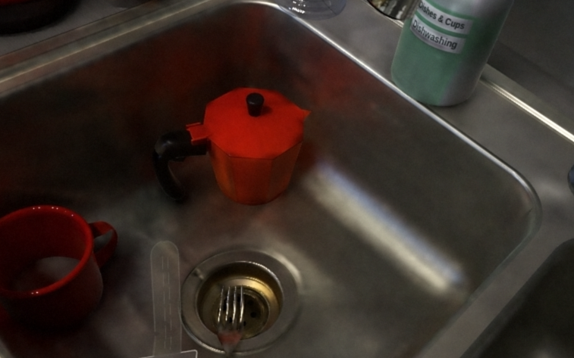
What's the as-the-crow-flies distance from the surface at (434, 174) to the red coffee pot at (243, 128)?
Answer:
19.3 centimeters
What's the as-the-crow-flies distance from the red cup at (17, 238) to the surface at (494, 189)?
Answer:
42.5 centimeters
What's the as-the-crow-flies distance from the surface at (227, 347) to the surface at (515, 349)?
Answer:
27.5 centimeters
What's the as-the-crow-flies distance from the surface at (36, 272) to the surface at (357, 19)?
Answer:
39.7 centimeters
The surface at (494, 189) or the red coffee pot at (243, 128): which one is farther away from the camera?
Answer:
The red coffee pot at (243, 128)
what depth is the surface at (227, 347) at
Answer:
53.2 centimeters
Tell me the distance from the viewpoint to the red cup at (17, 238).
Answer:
54.3 centimeters
